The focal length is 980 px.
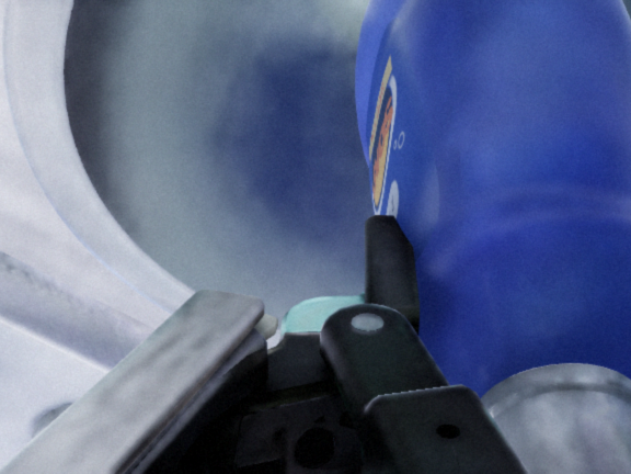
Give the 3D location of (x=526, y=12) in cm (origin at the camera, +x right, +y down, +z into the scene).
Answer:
(3.4, -3.6, 16.0)

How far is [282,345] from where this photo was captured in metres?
0.132

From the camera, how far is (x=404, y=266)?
0.484ft

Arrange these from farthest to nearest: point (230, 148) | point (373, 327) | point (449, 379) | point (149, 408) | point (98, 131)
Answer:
1. point (230, 148)
2. point (98, 131)
3. point (449, 379)
4. point (373, 327)
5. point (149, 408)

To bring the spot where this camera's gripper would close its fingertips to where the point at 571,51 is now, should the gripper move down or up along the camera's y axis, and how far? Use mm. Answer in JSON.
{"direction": "up", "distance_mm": 35}

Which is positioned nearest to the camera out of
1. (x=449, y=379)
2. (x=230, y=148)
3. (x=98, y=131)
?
(x=449, y=379)

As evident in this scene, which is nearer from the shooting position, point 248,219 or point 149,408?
point 149,408

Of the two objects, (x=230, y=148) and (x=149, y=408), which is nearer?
(x=149, y=408)

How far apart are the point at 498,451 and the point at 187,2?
161 mm

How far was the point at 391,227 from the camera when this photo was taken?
0.160 metres

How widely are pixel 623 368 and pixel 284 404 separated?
51 mm

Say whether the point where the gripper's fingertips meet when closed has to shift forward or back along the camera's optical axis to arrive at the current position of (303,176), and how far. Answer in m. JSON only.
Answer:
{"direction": "forward", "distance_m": 0.089}

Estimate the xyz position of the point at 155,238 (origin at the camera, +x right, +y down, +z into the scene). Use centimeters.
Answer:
(-3.7, 0.0, 22.9)

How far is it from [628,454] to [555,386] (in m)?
0.013

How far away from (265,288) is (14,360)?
0.062 meters

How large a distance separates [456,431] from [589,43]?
0.274 ft

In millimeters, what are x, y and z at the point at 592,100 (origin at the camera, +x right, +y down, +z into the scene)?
(43, -21, 151)

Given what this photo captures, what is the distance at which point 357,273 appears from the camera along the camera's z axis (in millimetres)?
259

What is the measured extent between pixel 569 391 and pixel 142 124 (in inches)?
5.12

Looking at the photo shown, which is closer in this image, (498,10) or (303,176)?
(498,10)

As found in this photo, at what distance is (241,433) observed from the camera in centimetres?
11.9

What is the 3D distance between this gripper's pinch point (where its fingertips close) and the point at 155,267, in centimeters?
9.1

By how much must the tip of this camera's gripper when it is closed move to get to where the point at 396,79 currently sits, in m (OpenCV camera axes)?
(-0.022, -0.033, 0.001)

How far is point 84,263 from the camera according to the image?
22.8cm

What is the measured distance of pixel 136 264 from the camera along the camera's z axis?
226 millimetres

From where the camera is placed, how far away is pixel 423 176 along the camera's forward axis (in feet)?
0.504

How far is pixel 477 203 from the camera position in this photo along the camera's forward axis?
0.144 m
